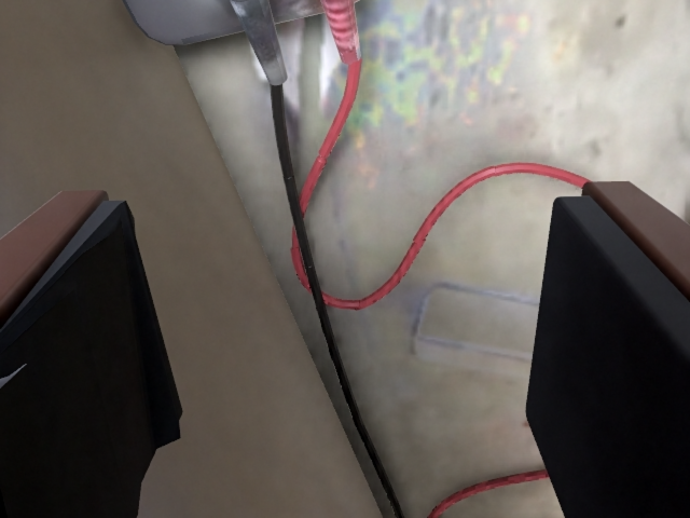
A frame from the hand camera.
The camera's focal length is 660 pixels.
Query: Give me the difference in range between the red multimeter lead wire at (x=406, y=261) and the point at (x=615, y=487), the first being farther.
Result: The gap is 184 mm.
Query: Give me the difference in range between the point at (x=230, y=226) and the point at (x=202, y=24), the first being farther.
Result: The gap is 27 mm.
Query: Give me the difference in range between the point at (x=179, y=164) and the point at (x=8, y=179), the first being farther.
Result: The gap is 73 mm.
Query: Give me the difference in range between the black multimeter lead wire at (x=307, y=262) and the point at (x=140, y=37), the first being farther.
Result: The gap is 47 mm.
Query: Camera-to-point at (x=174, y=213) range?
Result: It's roughly 168 mm from the lens.
